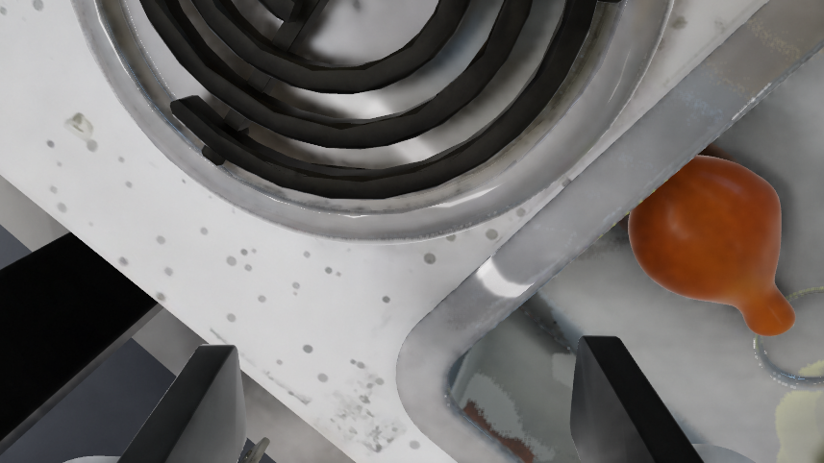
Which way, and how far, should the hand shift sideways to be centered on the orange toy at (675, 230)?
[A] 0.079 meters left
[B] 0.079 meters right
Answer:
[B] 0.079 meters right
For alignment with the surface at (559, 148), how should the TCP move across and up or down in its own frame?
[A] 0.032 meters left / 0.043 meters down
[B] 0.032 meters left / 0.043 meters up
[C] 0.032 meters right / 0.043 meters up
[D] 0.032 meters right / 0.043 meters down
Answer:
[C] 0.032 meters right / 0.043 meters up
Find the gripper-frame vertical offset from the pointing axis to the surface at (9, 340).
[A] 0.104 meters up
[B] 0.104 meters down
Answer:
[B] 0.104 meters down
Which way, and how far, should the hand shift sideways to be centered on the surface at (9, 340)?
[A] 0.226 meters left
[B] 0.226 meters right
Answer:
[A] 0.226 meters left
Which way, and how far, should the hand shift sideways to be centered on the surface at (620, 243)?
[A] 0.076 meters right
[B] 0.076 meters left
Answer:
[A] 0.076 meters right
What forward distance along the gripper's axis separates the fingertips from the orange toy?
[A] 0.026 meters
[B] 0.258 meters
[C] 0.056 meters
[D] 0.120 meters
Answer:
[C] 0.056 meters
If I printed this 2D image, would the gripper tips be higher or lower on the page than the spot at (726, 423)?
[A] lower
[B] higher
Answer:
[B] higher
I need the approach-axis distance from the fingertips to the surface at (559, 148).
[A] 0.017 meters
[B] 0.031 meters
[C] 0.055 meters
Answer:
[A] 0.017 meters
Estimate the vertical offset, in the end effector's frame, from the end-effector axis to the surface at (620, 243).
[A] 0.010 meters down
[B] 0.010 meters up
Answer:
[A] 0.010 meters down
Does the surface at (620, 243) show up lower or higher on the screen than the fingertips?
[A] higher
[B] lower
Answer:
[A] higher
